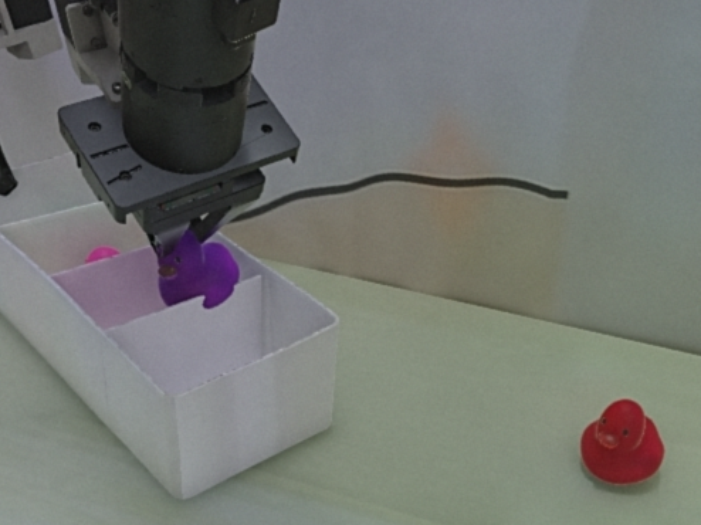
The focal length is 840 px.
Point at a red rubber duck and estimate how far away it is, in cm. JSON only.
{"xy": [633, 450], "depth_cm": 48.7}
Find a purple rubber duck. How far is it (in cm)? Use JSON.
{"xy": [196, 278], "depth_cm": 49.6}
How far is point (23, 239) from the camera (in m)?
0.556
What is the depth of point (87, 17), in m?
0.427
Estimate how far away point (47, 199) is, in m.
0.631
